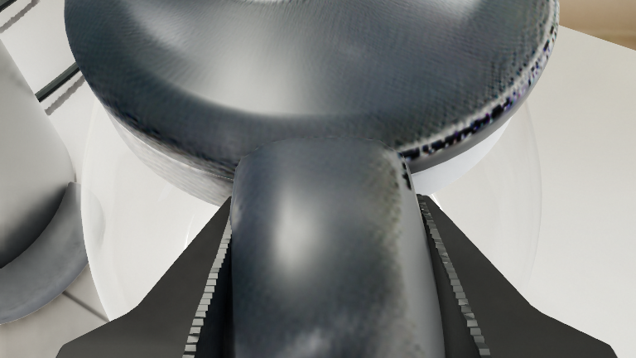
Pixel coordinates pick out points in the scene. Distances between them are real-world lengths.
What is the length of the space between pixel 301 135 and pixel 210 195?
0.076 feet

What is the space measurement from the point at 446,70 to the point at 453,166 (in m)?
0.017

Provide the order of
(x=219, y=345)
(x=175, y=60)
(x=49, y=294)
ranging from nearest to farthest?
(x=219, y=345) → (x=175, y=60) → (x=49, y=294)

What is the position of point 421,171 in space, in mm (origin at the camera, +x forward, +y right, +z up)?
(80, 17, 1)

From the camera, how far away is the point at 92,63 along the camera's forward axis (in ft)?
0.266

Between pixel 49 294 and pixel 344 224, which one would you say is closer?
pixel 344 224

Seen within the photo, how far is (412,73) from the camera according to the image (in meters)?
0.076

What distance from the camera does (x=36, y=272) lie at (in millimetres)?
230

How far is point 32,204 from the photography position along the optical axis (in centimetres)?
22.3

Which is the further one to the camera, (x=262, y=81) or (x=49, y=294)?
(x=49, y=294)

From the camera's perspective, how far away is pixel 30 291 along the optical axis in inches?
8.93

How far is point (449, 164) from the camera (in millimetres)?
83

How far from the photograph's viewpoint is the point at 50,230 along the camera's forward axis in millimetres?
240

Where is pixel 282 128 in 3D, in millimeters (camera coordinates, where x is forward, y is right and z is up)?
(72, -5, 7)

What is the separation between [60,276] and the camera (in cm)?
23.2

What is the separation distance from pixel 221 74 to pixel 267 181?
2.1 cm

